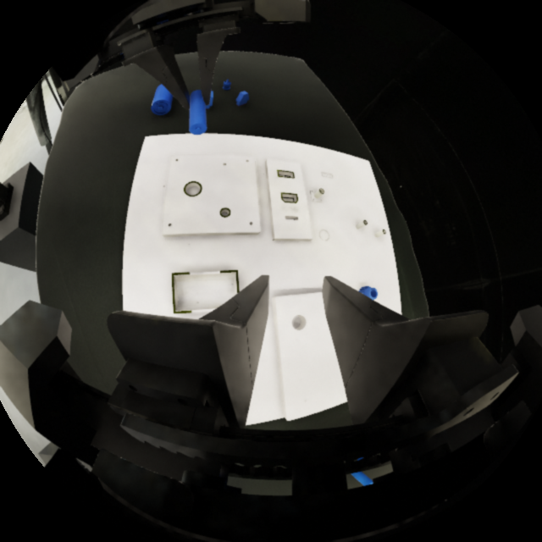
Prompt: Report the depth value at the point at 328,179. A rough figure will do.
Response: 11 inches

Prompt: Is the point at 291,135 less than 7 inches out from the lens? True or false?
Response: False

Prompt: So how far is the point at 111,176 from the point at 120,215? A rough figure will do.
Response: 3 inches

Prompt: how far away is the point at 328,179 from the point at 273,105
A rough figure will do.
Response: 7 inches

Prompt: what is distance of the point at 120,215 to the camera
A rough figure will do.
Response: 8 inches

